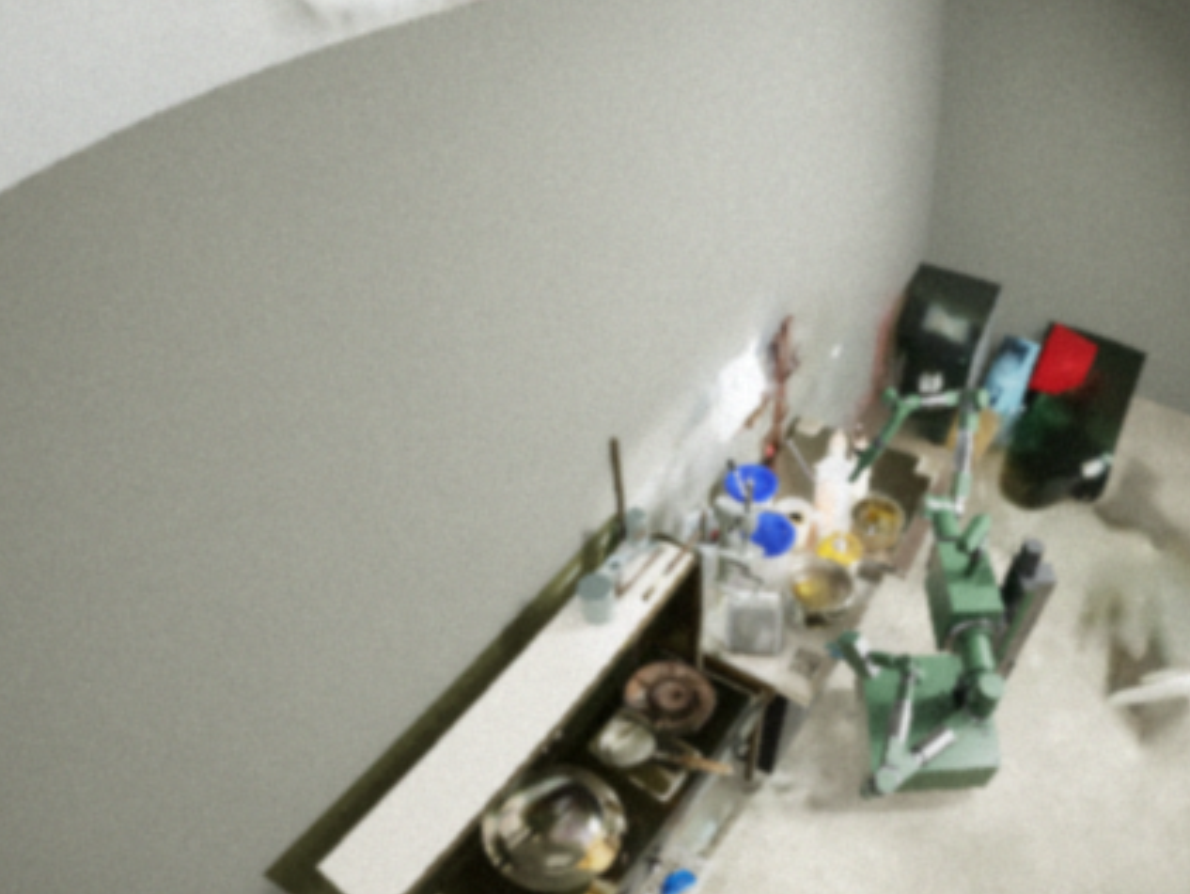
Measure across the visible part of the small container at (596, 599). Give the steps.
Real span ≈ 12.9 cm
Edges: (592, 572), (600, 625)
Span in the image = √((600 − 592)² + (625 − 572)²) = 54 px
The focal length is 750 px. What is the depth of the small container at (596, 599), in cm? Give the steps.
Depth = focal length × real span ÷ span in the image = 750 × 12.9 ÷ 54 = 179.2 cm
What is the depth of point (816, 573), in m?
2.383
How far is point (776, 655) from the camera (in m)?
2.185
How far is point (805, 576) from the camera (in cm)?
238.1
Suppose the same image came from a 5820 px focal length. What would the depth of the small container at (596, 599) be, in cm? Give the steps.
Depth = focal length × real span ÷ span in the image = 5820 × 12.9 ÷ 54 = 1390.3 cm
